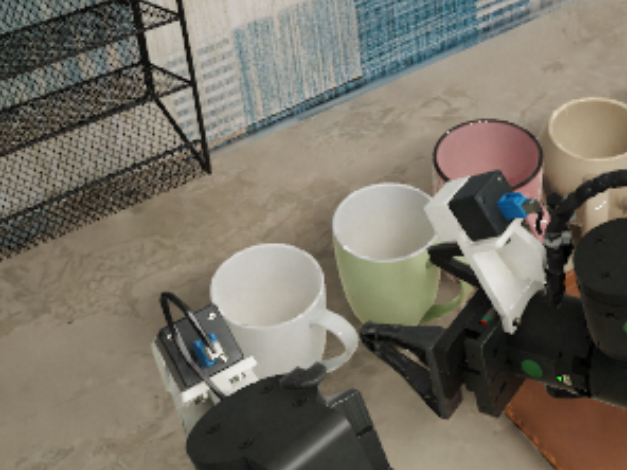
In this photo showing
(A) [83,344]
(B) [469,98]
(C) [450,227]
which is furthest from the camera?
(B) [469,98]

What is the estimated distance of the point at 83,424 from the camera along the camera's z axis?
993 mm

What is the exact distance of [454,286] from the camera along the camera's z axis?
105.5 centimetres

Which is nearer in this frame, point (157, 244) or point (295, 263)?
point (295, 263)

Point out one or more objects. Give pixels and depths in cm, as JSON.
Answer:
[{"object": "black wire mesh shelf", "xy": [128, 1], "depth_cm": 102.9}]

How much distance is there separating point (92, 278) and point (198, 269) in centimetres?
9.1

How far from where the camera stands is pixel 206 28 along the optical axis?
1.150 metres

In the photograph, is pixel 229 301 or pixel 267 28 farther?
pixel 267 28

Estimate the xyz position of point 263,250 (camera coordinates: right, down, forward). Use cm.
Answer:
(-3.8, 1.2, 96.7)

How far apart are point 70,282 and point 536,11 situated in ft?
1.922

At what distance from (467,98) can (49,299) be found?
1.431ft

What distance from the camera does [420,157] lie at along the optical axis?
1168 millimetres

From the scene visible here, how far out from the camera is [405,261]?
942mm

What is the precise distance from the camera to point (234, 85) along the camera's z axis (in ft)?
3.954

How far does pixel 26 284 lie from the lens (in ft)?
3.614

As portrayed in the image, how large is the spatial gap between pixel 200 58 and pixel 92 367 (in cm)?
30.9

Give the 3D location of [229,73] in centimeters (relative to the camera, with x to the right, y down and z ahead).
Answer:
(-7.8, -15.2, 119.4)

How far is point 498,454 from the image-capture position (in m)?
0.938
